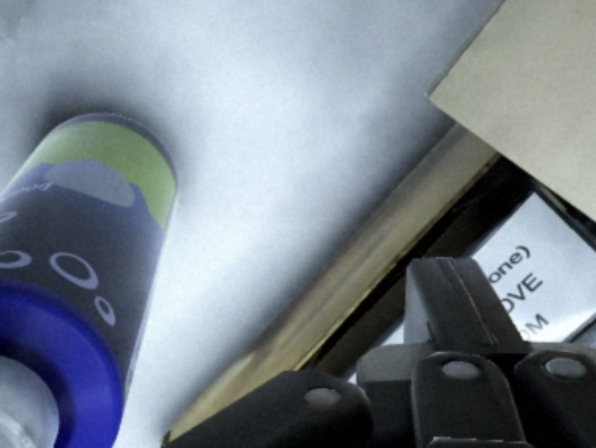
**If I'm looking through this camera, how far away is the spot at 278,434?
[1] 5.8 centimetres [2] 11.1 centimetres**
2

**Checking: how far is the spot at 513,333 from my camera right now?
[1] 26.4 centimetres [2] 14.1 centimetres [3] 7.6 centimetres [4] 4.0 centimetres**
2

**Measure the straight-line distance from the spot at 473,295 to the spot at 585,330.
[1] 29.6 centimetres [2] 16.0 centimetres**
2

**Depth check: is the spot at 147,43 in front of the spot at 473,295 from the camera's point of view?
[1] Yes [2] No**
2

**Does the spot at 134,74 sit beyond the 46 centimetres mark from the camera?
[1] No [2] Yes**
1

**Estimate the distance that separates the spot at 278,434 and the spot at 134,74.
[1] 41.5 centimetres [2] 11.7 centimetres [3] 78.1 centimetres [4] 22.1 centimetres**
4

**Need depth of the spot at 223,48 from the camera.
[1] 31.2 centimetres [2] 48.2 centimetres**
1

